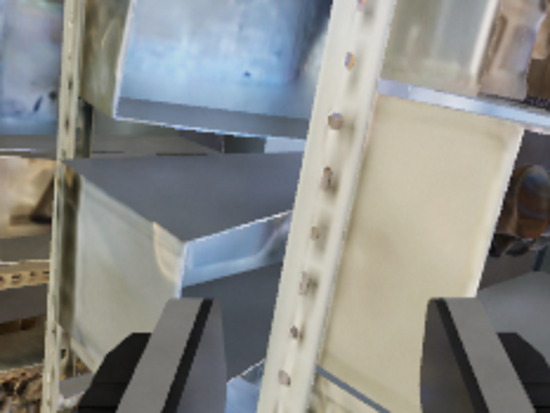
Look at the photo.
(1) Which of these is closer to the viewer: the spot at [230, 55] or the spot at [480, 76]?
Solution: Should be the spot at [480, 76].
(2) Q: distance between the spot at [230, 55] and the spot at [485, 199], in inches? Round it.
Solution: About 15 inches.
(3) distance from the spot at [444, 215] to the spot at [154, 213], in inches? Round it.
Solution: ~8 inches
(4) the depth at the spot at [444, 215], in inches? Round it.
Solution: Its depth is about 8 inches.
(5) Which is further off, the spot at [485, 213] or the spot at [362, 201]?
Solution: That's the spot at [362, 201].
